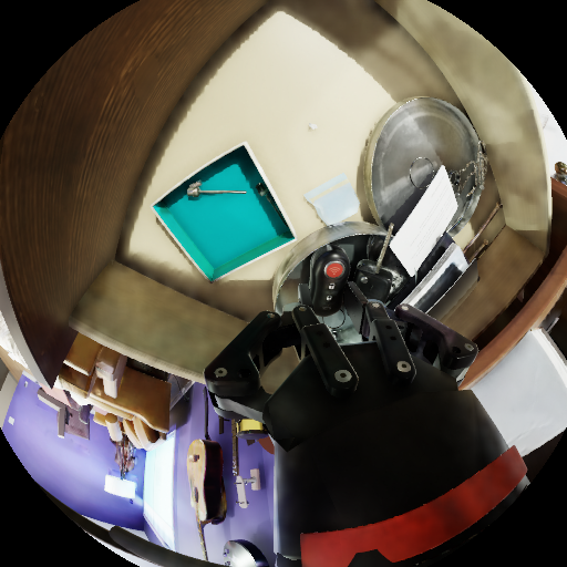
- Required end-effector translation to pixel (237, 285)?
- 7.2 centimetres left, 0.2 centimetres up and 1.2 centimetres forward in the gripper frame.
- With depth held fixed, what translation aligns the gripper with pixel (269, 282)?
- Shift it 4.5 centimetres left and 0.3 centimetres up.
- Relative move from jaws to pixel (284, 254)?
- Move 3.3 centimetres left, 2.9 centimetres up and 1.0 centimetres forward.
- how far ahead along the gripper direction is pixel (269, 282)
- Approximately 1.5 centimetres.
